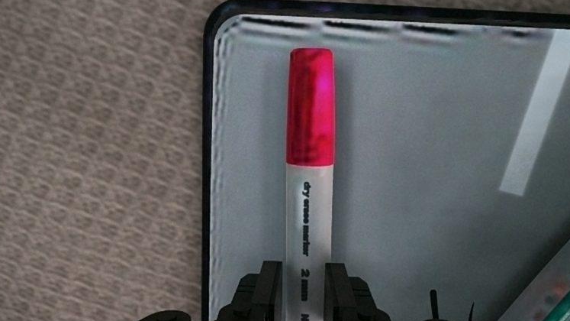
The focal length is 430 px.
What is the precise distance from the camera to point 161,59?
0.567 feet

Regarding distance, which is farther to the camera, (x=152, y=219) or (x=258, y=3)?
(x=152, y=219)

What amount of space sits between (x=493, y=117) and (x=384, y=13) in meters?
0.056

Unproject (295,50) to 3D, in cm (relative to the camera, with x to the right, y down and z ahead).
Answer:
(0.3, -3.6, 14.1)

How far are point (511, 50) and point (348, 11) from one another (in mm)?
61

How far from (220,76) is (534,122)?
4.70 inches

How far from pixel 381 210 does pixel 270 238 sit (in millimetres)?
46

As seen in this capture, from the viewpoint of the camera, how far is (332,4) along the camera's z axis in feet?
0.524

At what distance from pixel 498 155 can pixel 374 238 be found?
57 mm

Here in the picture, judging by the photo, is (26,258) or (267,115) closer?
(267,115)

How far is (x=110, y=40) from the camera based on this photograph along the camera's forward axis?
173 mm

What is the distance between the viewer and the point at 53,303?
19.1 cm

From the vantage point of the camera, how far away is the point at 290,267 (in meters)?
0.152

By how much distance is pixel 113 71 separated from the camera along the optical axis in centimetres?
17.5

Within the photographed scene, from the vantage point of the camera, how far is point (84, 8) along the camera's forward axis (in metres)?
0.172

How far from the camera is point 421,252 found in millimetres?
171

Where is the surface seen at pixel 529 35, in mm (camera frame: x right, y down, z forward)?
(88, -45, 157)

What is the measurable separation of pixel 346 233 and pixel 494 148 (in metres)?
0.065

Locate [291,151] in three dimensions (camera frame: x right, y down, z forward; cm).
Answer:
(0.2, -0.3, 14.5)

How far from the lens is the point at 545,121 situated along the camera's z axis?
0.528 feet
